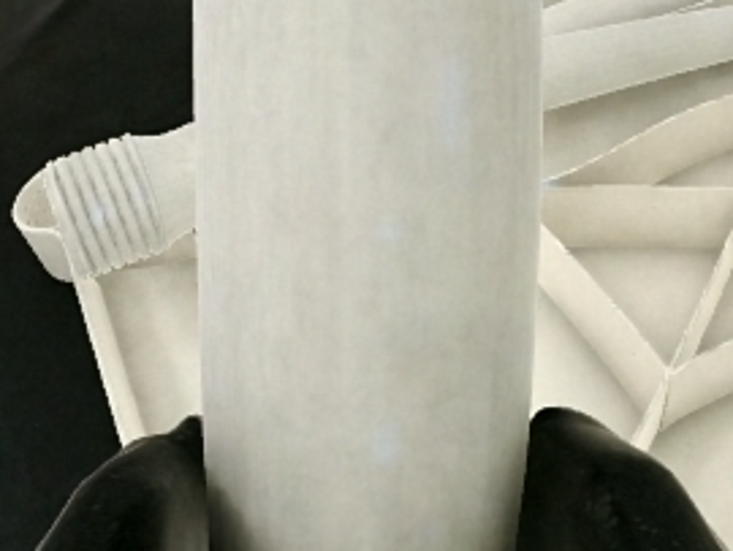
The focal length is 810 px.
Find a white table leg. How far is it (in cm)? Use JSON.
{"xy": [324, 335], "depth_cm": 7.2}
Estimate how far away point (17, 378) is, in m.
0.378
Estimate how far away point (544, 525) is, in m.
0.082
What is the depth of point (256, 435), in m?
0.079
